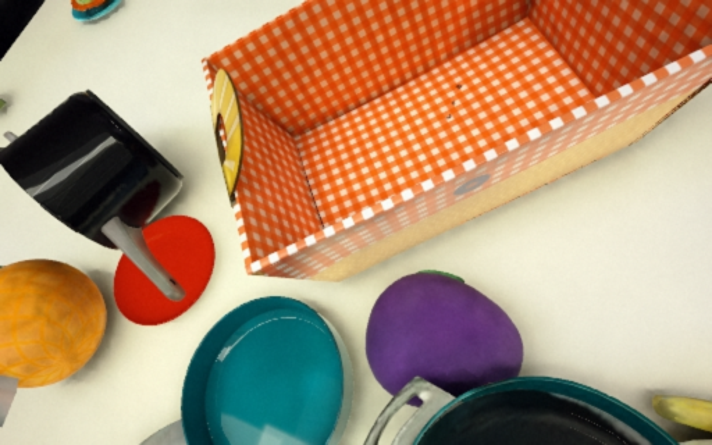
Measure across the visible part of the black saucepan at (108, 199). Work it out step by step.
Real size ≈ 8.3 cm
Endpoints: (78, 233), (155, 149)
Size in pixels = √((155 − 78)² + (233 − 149)²) = 114 px
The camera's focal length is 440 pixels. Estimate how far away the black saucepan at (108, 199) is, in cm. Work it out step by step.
Depth = focal length × real size ÷ size in pixels = 440 × 8.3 ÷ 114 = 32.0 cm
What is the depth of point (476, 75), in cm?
33.7
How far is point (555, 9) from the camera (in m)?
0.305
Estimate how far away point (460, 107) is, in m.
0.329
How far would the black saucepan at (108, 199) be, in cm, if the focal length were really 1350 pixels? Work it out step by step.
Depth = focal length × real size ÷ size in pixels = 1350 × 8.3 ÷ 114 = 98.3 cm
